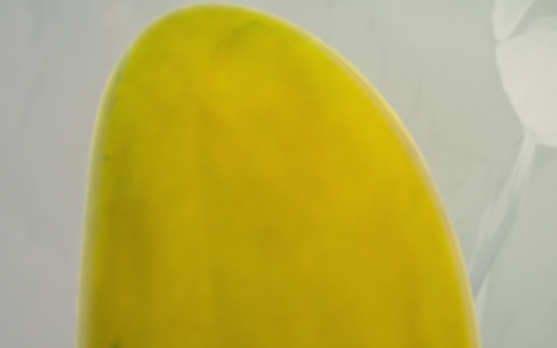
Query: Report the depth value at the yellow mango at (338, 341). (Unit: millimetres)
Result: Maybe 57mm.
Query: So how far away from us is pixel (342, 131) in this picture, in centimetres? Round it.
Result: Estimated at 6cm.
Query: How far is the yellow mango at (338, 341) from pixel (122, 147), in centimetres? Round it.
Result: It comes to 3cm.
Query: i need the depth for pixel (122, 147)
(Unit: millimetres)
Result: 62mm from the camera.
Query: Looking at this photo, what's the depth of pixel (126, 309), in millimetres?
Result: Its depth is about 61mm.
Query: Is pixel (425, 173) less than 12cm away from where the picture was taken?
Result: yes
